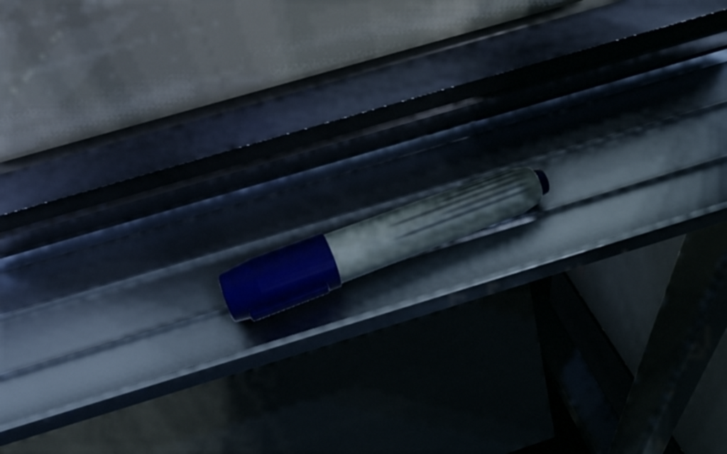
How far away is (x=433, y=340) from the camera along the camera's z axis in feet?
2.506

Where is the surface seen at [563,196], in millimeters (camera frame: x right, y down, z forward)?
(77, -12, 246)

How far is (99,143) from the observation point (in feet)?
0.774

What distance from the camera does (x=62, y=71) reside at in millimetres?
217

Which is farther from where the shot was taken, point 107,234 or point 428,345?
point 428,345

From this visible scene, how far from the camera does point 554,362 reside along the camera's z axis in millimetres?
851

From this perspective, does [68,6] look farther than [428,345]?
No

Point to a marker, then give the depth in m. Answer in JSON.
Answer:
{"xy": [292, 277], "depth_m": 0.214}

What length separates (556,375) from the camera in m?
0.842

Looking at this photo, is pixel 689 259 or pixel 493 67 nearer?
pixel 493 67

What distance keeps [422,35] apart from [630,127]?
0.318 feet

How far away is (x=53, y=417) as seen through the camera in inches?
7.98

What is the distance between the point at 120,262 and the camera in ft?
0.840

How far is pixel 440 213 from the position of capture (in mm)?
225

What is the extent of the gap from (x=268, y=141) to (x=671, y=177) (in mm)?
157

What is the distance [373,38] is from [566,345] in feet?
2.361

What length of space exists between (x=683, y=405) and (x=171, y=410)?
533 mm

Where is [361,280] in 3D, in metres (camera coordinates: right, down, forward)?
(-0.001, 0.020, 0.233)
